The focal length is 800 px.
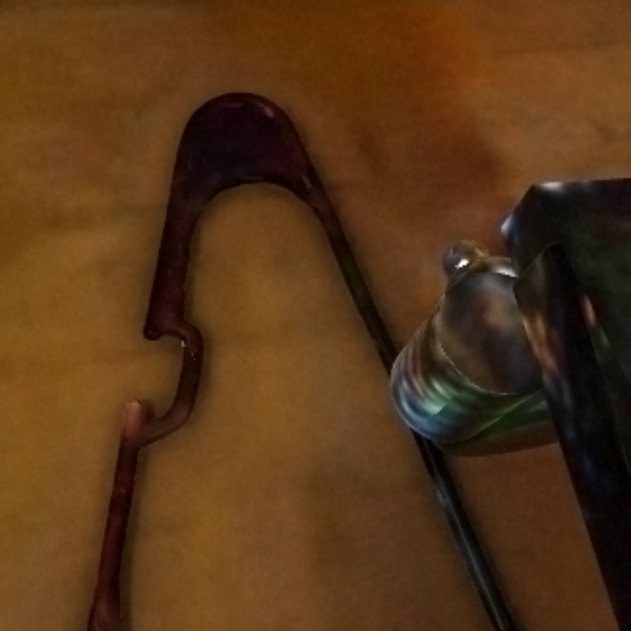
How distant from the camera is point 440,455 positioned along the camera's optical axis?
0.28 m

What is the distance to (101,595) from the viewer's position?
0.805ft

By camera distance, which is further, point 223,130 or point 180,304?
point 223,130

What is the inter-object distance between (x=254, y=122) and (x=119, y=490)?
14.8 cm

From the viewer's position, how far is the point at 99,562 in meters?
0.25

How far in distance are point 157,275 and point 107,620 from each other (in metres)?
0.11

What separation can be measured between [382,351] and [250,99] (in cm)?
11.4

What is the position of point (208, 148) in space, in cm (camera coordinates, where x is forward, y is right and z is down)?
(30.6, -4.2, -6.5)

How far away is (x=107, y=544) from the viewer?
0.821 ft

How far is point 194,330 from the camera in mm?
278

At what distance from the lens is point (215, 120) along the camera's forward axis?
12.26 inches

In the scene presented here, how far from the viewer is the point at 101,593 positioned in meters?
0.24

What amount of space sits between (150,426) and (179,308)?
0.138 feet

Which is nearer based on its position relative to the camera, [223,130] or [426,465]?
[426,465]

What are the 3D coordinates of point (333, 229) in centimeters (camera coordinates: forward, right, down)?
(30.0, 0.7, -3.3)

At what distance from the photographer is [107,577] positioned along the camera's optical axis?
247 mm

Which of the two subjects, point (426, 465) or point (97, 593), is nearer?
point (97, 593)
